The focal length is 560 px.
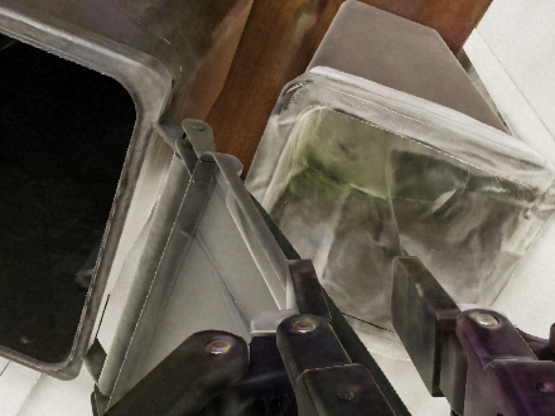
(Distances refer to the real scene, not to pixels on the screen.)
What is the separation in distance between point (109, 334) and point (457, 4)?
1021 millimetres

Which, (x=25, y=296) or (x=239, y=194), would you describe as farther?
(x=25, y=296)

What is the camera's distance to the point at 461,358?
125mm

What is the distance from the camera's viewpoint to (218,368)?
109 mm

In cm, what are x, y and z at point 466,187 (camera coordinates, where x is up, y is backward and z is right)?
(3.5, -89.3, 29.8)

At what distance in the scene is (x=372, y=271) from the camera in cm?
95.9

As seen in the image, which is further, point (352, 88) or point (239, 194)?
point (352, 88)

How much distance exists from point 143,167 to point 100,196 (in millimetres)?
496

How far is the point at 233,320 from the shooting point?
47.4cm

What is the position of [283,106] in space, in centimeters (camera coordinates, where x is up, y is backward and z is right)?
(12.8, -69.4, 0.7)

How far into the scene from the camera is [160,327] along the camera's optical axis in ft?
1.956

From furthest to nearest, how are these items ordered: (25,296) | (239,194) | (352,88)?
(25,296) > (352,88) > (239,194)

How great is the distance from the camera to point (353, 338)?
37.5cm

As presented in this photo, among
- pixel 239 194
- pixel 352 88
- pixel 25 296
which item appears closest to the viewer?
pixel 239 194

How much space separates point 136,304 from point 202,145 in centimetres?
22.6

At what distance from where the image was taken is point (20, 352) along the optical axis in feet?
2.470

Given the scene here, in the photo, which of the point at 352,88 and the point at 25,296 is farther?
the point at 25,296

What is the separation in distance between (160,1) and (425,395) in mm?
699

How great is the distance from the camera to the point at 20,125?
111.2 centimetres

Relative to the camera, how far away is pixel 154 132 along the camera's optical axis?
562mm

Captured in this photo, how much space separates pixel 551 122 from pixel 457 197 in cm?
18.3

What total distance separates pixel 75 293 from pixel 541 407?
0.844 meters

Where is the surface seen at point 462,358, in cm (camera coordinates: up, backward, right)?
(-3.2, -12.5, 3.9)
